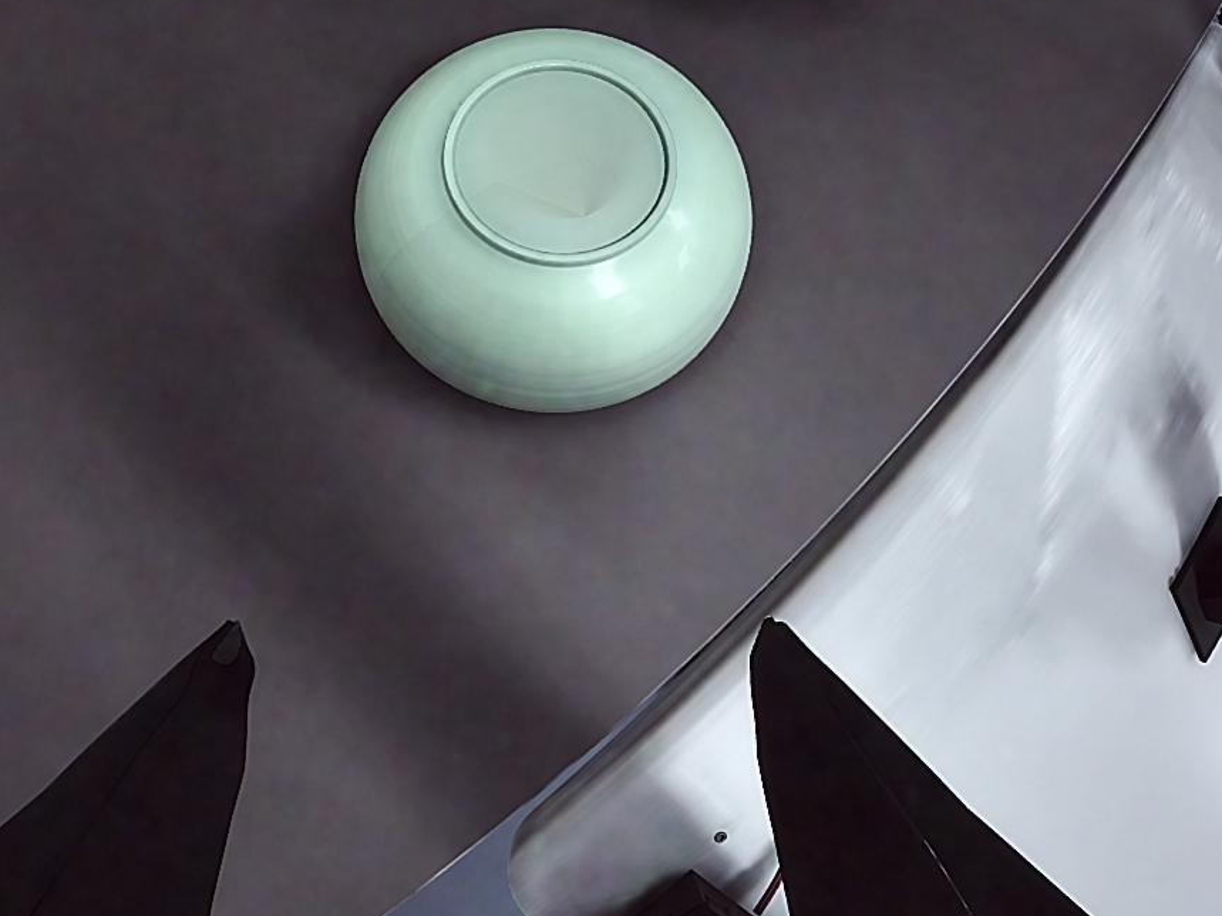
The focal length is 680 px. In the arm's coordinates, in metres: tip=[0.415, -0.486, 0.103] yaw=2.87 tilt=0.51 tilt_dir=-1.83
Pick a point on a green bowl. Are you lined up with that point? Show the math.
Green bowl: pixel (495, 181)
Spot straight below the gripper: (514, 521)
Error right in the picture ~ -0.004 m
Error up in the picture ~ 0.096 m
Picture right, in the arm's axes = (cos(yaw), sin(yaw)) = (cos(2.87), sin(2.87)) = (-0.963, 0.268)
Picture up, in the arm's axes = (-sin(yaw), cos(yaw)) = (-0.268, -0.963)
Move = error right * picture right + error up * picture up = -0.004 * (-0.963, 0.268) + 0.096 * (-0.268, -0.963) = (-0.022, -0.094) m
Target = tip + move = (0.415, -0.486) + (-0.022, -0.094) = (0.393, -0.580) m
Distance to move = sqrt((-0.022)**2 + (-0.094)**2) = 0.097 m
Lined up (within 0.02 m)? 0.097 >= 0.02, so no
